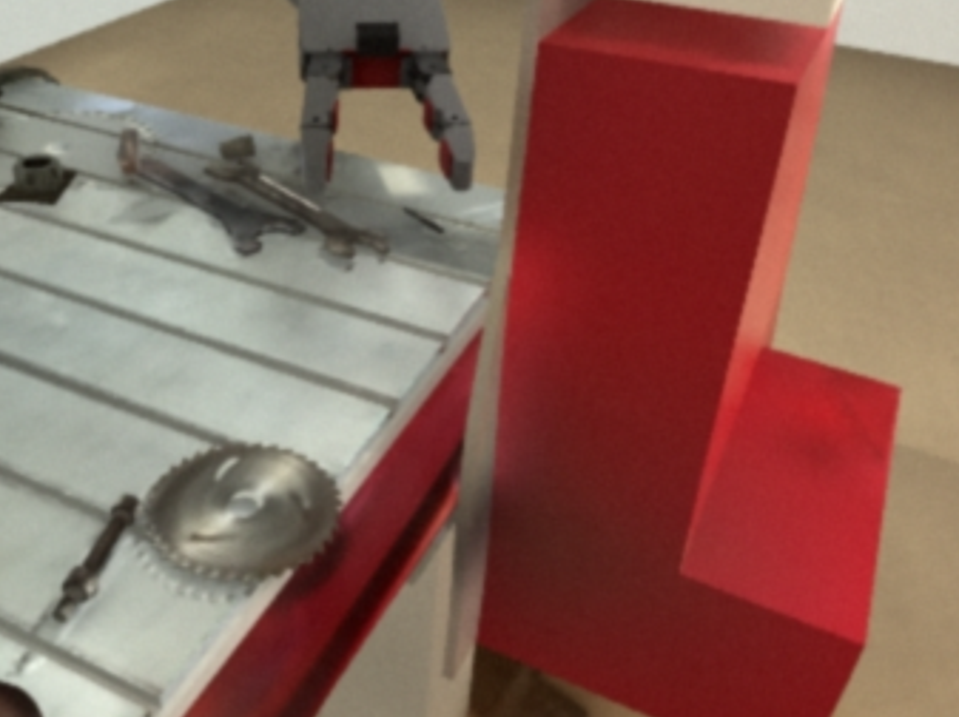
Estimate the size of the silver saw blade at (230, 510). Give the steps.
Actual span ≈ 11.6 cm
Edges: (148, 497), (337, 527)
Span in the image = √((337 − 148)² + (527 − 497)²) = 191 px
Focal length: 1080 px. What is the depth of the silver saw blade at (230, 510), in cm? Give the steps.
Distance from the camera = focal length × actual span ÷ span in the image = 1080 × 11.6 ÷ 191 = 65.6 cm
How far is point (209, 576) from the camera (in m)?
0.59
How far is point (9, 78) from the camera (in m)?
1.24
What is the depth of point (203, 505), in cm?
64.3
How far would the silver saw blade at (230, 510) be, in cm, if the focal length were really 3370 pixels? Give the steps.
Distance from the camera = focal length × actual span ÷ span in the image = 3370 × 11.6 ÷ 191 = 204.7 cm
